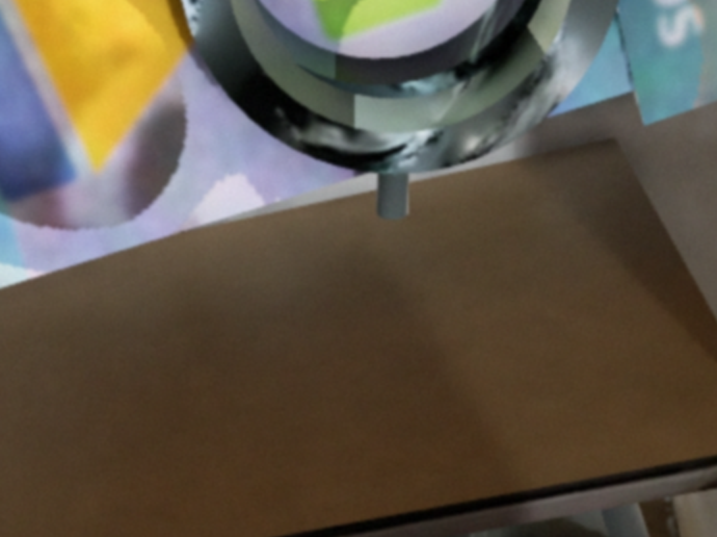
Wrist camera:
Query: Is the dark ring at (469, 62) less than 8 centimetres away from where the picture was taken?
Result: Nope
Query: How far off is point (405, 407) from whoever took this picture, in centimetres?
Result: 23
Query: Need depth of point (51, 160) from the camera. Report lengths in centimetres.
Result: 20
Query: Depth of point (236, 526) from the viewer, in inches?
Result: 8
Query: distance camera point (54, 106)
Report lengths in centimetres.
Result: 19
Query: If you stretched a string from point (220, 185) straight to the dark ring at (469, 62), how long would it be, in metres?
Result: 0.05
